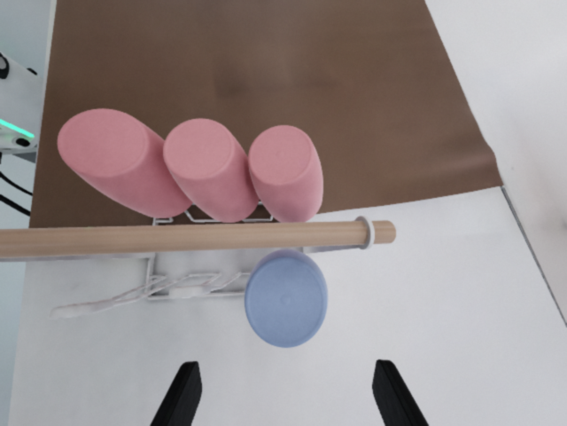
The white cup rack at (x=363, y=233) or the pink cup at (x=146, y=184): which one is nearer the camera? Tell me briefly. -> That would be the white cup rack.
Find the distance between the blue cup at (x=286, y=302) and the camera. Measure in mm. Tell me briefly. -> The camera is 111 mm from the blue cup at (x=286, y=302).
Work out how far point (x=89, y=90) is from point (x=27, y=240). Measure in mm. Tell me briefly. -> roughly 373 mm
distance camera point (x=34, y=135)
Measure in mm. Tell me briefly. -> It's about 362 mm away.
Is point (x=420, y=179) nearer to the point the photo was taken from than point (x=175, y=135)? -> no
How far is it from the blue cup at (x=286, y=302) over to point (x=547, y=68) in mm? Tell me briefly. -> approx 820 mm
